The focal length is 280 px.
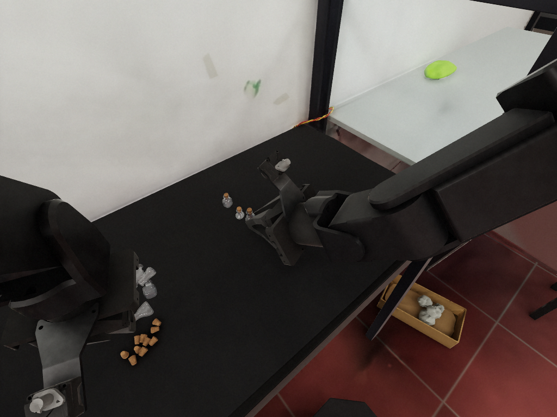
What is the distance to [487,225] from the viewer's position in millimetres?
243

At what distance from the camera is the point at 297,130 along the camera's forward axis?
68.3 cm

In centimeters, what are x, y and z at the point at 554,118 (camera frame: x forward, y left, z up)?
(21.9, -21.9, 7.1)

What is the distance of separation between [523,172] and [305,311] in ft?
0.911

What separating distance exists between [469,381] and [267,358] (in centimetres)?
97.8

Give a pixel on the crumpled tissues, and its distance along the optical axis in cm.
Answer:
(428, 315), 101.9 cm

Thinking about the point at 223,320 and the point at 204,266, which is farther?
the point at 204,266

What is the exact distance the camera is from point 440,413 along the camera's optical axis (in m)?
0.876

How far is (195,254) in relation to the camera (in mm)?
438

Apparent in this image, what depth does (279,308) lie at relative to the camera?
37.8 cm

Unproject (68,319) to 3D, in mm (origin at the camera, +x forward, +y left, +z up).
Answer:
(232, 176, -94)

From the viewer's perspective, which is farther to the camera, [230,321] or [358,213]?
[230,321]

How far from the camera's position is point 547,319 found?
1072 mm

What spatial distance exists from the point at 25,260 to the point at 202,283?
25.9cm

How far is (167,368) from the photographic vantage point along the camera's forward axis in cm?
32.9

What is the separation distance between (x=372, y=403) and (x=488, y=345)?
1.630ft

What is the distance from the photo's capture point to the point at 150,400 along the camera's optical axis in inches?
12.12

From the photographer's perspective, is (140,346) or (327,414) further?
(327,414)
